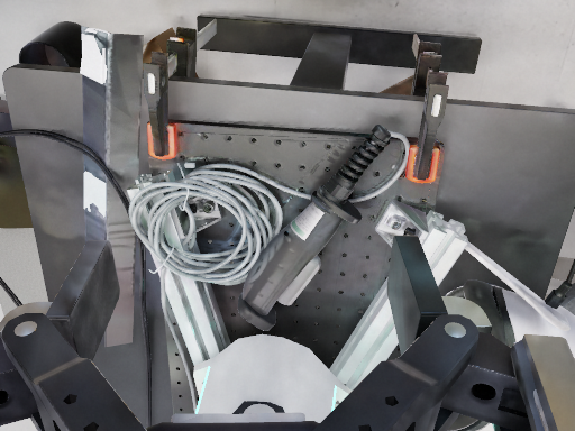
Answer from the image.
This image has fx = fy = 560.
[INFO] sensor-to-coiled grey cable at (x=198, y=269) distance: 23.6 in
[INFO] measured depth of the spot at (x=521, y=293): 20.5 in
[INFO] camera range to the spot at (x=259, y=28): 45.6 in
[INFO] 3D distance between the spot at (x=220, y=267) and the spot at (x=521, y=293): 11.9 in
